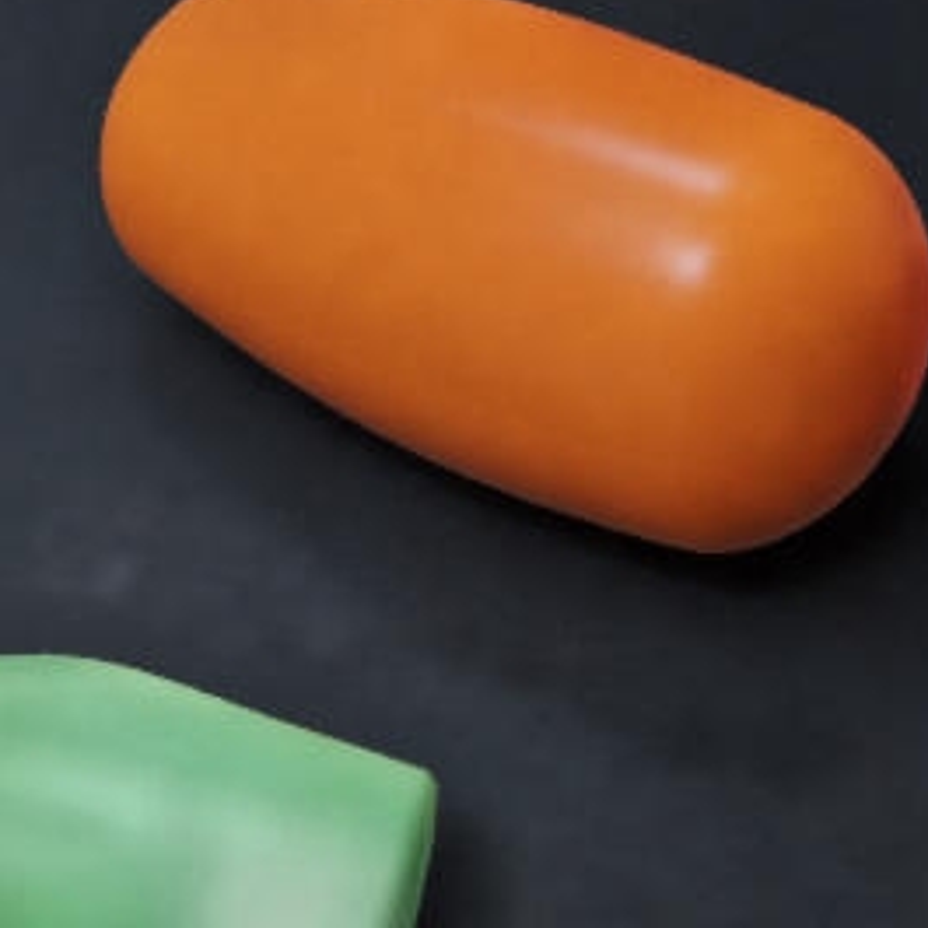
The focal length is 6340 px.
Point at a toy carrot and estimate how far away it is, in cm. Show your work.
Location: (358, 180)
Endpoints: (112, 93), (916, 395)
Span in pixels = √((916 - 112)² + (395 - 93)²) = 859 px
Real span ≈ 6.0 cm
Depth = focal length × real span / span in pixels = 6340 × 6.0 / 859 = 44.3 cm
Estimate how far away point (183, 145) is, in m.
0.44
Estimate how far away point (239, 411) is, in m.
0.45
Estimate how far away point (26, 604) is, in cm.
43.9
